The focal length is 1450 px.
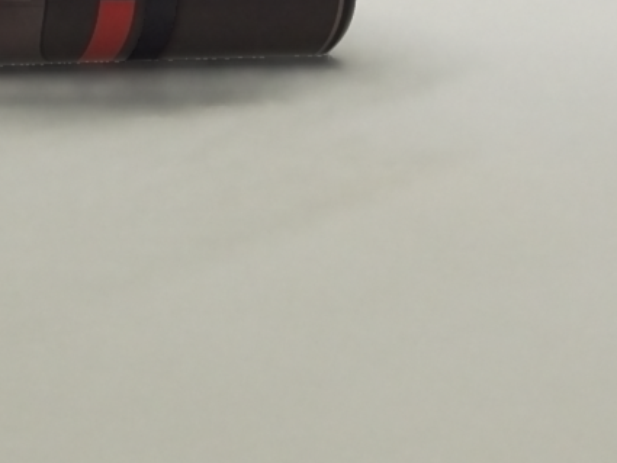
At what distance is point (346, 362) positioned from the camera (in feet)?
0.61

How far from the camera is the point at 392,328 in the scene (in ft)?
0.65

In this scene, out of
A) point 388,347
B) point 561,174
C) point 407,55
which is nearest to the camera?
point 388,347

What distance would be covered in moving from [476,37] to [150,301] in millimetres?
290

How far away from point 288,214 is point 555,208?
5.7 cm

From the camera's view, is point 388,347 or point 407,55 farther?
point 407,55

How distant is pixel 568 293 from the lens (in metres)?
0.23

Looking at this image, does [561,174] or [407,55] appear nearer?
[561,174]

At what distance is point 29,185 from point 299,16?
15.0 cm

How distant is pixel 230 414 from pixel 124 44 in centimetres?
19.1

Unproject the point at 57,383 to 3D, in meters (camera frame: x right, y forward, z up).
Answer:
(-0.029, 0.165, -0.017)

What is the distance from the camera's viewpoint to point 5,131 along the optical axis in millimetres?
270

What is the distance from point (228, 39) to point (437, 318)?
0.564ft

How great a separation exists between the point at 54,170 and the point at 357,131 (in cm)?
8.4

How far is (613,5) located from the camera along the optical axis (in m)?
0.60

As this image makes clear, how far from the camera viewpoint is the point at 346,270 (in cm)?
22.0

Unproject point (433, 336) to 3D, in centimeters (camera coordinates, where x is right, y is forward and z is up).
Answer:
(1.7, 19.9, -1.4)

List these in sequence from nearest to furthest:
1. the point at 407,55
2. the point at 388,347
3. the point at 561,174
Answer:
the point at 388,347, the point at 561,174, the point at 407,55

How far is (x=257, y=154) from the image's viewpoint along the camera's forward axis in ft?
0.92

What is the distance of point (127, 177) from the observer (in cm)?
25.2

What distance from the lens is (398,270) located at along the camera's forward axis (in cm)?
22.4

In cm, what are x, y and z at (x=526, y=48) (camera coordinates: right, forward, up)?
(6.7, 45.7, 5.7)
